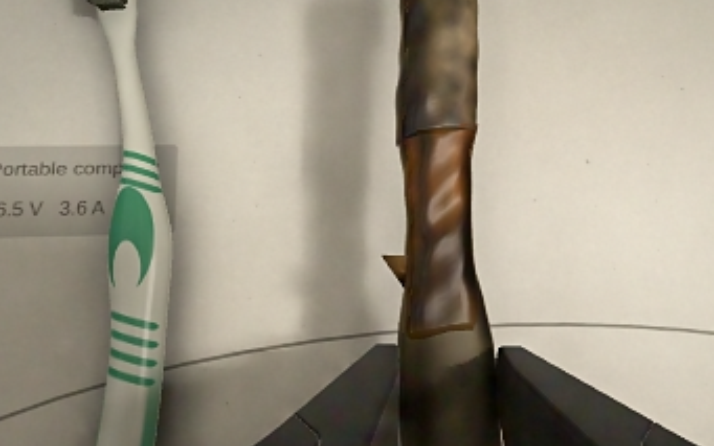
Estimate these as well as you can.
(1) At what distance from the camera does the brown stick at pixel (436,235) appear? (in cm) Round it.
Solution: 11 cm
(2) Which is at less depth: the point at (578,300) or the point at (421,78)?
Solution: The point at (421,78)
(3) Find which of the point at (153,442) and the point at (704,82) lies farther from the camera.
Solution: The point at (704,82)
